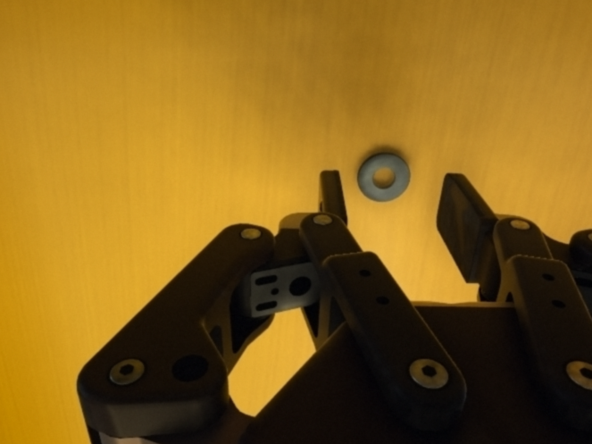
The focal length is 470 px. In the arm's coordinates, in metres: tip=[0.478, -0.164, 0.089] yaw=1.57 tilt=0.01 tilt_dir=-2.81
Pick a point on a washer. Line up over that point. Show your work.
Washer: at (401, 176)
Where the gripper would land: (381, 178)
Gap right in the picture ≈ 0.007 m
Gap up in the picture ≈ 0.003 m
Picture right, in the arm's axes = (cos(yaw), sin(yaw)) = (cos(1.57), sin(1.57)) = (0.001, 1.000)
Picture up, in the arm's axes = (-sin(yaw), cos(yaw)) = (-1.000, 0.001)
Move = gap right × picture right + gap up × picture up = 0.007 × (0.001, 1.000) + 0.003 × (-1.000, 0.001) = (-0.003, 0.007) m
New position = tip + move = (0.478, -0.164) + (-0.003, 0.007) = (0.475, -0.157) m
Length of the move = √((-0.003)² + 0.007²) = 0.008 m
Already lined up (within 0.02 m)? 0.008 < 0.02, so yes
